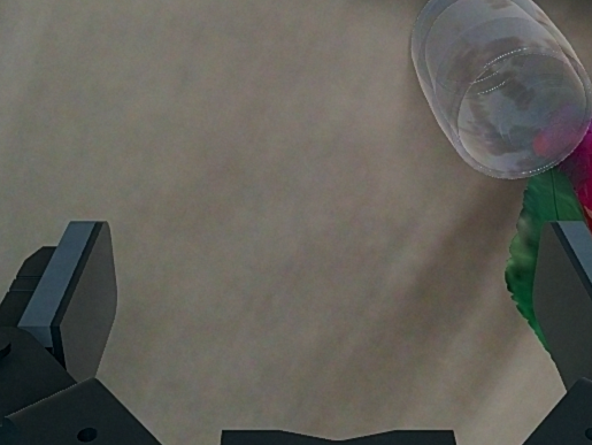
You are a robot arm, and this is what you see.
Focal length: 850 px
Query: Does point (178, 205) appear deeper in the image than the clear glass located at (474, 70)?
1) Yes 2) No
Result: 1
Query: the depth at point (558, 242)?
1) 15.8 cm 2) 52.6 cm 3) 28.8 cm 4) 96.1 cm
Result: 1
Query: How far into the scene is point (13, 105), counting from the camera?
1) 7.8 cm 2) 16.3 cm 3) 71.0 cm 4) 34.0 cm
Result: 4
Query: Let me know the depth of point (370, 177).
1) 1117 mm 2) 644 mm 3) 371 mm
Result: 3
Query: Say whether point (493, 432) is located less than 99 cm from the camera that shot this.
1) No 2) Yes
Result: 2
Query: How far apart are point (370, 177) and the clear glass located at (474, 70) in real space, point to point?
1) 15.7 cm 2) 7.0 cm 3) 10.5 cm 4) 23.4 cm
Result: 3
